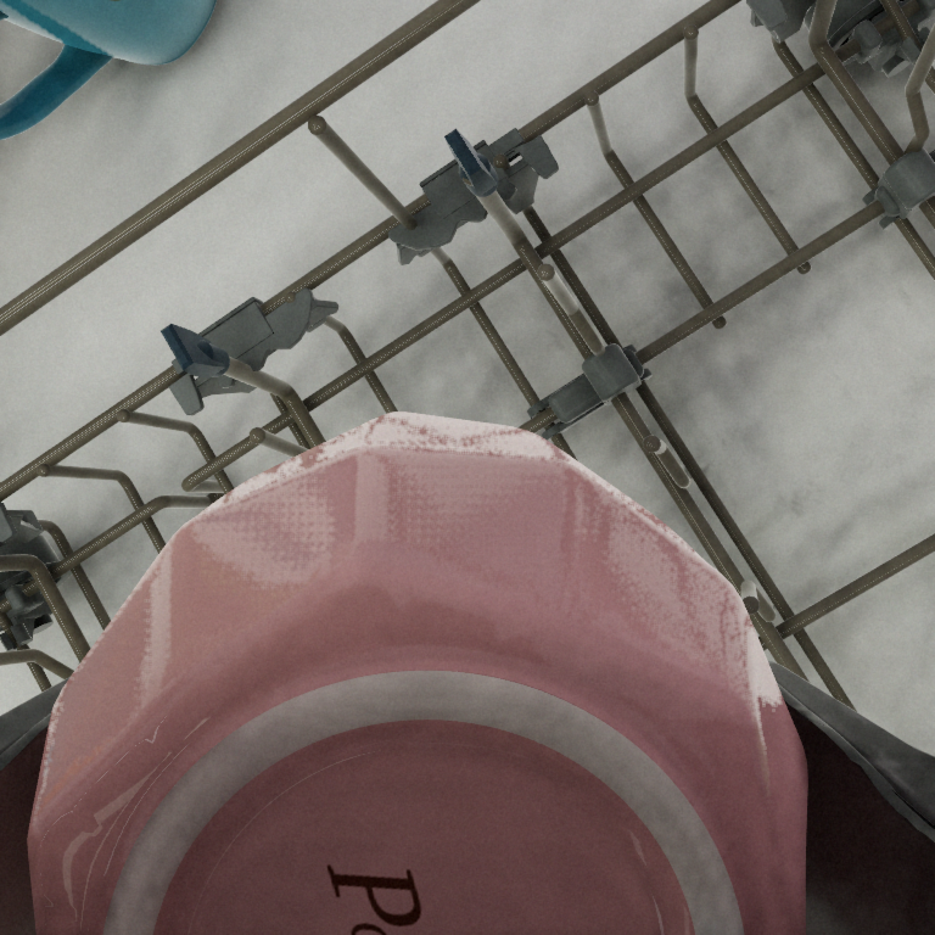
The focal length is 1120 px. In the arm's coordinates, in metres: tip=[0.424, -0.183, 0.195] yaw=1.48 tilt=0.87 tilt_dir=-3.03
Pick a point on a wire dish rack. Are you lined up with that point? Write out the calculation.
Wire dish rack: at (295, 311)
Spot straight below the gripper: (608, 569)
Error right in the image ≈ -0.077 m
Error up in the image ≈ 0.073 m
Image right, in the arm's axes = (cos(yaw), sin(yaw)) = (cos(1.48), sin(1.48)) = (0.091, 0.996)
Image up, in the arm's axes = (-sin(yaw), cos(yaw)) = (-0.996, 0.091)
Move = error right × image right + error up × image up = -0.077 × (0.091, 0.996) + 0.073 × (-0.996, 0.091) = (-0.080, -0.070) m
Target = tip + move = (0.424, -0.183) + (-0.080, -0.070) = (0.344, -0.253) m
Distance to move = √((-0.080)² + (-0.070)²) = 0.106 m
Lined up (within 0.02 m)? 0.106 ≥ 0.02, so no
